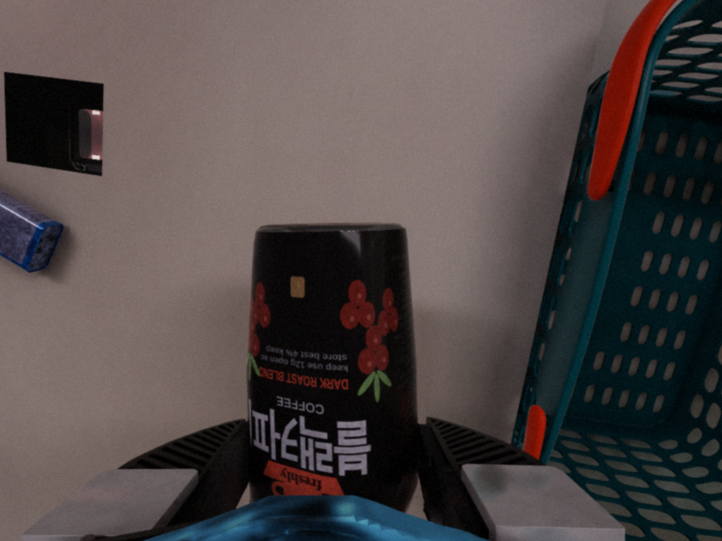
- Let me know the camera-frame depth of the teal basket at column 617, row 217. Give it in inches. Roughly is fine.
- Estimated at 8 inches.
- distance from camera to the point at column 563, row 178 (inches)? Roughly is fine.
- The camera is 11 inches from the point at column 563, row 178.
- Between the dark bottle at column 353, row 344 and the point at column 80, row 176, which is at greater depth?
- Farther: the point at column 80, row 176
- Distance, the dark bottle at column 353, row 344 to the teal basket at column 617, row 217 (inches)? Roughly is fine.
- Approximately 6 inches.
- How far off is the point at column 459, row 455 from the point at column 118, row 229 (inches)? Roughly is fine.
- Looks like 11 inches.
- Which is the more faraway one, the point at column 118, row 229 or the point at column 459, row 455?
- The point at column 118, row 229.
